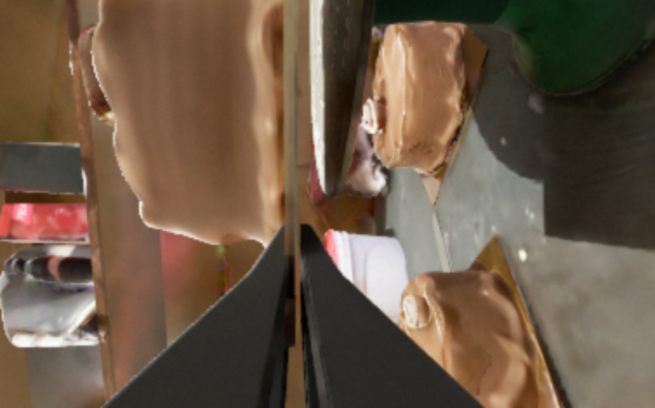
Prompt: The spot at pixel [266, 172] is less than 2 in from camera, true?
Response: no

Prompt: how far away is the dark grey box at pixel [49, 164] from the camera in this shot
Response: 22 in

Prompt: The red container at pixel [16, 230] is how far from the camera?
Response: 22 in

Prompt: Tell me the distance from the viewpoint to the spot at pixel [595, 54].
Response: 9 in

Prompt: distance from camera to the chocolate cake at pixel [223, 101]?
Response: 4 in

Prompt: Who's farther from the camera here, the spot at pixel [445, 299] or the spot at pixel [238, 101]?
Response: the spot at pixel [445, 299]

